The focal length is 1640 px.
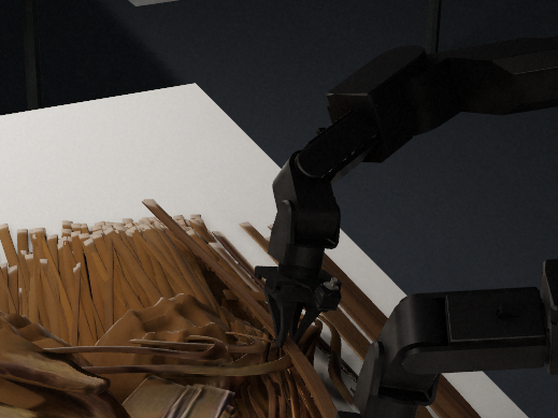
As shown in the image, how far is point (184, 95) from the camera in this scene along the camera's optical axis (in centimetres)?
319.3

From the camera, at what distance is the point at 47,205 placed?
9.143 ft

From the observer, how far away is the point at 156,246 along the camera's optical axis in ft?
8.39

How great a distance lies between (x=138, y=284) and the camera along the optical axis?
2442 millimetres

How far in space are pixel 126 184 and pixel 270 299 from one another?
0.76 meters

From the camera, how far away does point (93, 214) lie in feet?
9.06

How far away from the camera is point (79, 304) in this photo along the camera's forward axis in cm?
244.5

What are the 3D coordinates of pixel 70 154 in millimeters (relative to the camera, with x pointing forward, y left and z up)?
(2959, 377, 99)

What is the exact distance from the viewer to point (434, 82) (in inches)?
90.33

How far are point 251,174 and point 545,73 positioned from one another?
0.81 metres

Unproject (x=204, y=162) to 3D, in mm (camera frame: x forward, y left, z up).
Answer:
(2940, 133, 83)

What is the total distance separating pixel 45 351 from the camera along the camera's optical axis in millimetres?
2068

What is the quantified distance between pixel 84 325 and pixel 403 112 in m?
0.57

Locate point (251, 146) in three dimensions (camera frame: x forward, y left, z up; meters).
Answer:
(3.001, 0.051, 0.114)

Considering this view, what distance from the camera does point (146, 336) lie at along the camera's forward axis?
2176 millimetres
